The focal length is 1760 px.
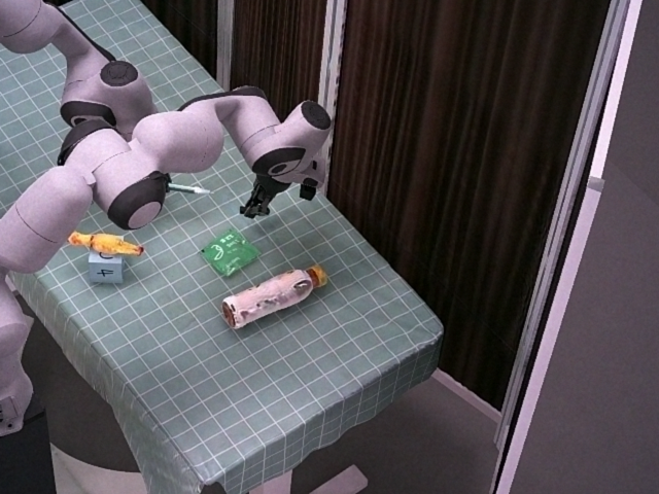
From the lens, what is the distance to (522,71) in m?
3.35

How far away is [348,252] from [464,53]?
50.4 cm

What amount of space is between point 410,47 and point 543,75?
1.066 ft

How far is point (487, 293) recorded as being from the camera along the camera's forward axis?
12.800ft

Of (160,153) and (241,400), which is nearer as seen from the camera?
(160,153)

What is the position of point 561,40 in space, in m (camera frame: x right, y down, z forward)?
(0.425, -0.378, 3.224)

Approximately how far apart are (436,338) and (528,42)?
64.0 cm

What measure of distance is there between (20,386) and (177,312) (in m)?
0.38

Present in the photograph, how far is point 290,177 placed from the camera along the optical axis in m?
3.46

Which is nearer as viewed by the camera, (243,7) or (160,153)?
(160,153)

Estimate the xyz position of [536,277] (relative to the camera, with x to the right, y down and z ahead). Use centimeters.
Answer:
(44.1, 6.5, 373.9)

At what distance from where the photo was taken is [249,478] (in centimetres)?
342.3

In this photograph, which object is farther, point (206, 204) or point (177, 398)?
point (206, 204)

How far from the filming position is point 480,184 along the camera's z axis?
3660mm

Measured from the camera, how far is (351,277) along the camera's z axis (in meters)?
3.62

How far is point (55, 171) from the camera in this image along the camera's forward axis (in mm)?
3004

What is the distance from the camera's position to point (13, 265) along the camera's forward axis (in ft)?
9.95
